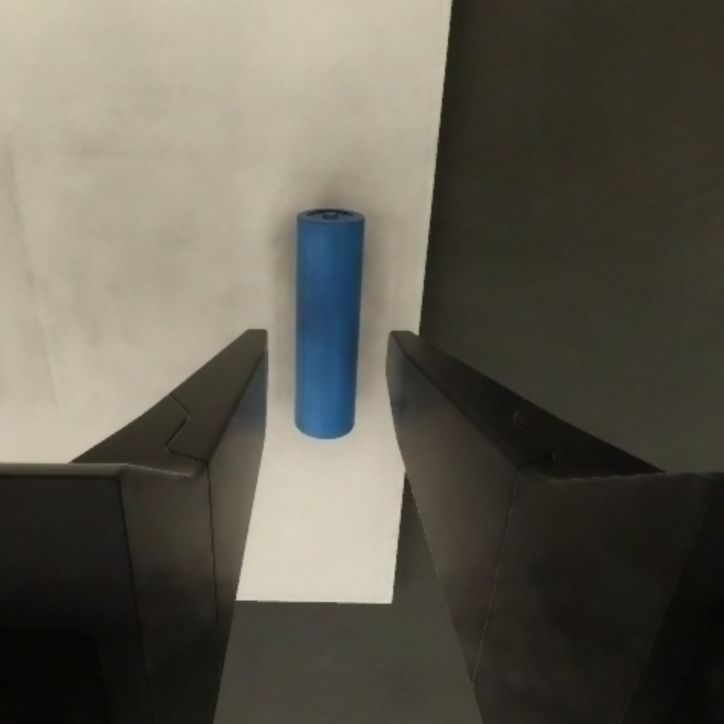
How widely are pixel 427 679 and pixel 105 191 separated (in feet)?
0.582

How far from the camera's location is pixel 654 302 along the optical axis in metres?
0.142

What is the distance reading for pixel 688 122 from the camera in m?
0.122

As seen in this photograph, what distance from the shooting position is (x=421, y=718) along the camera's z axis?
0.665ft

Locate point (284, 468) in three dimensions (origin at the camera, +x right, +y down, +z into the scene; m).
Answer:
(-0.022, 0.026, 0.145)

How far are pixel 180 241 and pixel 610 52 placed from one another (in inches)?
3.88

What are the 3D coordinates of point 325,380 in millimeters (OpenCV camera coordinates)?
(-9, 3, 117)

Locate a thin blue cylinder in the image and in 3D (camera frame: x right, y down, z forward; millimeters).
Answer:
[334, 349], at (-7, -4, 114)

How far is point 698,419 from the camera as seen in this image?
16.0cm

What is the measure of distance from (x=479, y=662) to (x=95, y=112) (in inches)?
4.47

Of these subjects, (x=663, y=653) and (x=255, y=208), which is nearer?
(x=663, y=653)

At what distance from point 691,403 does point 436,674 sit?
4.47 inches

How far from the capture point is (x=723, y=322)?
14.7 cm

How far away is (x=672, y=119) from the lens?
0.398ft

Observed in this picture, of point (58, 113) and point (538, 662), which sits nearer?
point (538, 662)

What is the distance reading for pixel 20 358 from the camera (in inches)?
4.75

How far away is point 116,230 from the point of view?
0.110 meters

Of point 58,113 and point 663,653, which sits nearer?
point 663,653
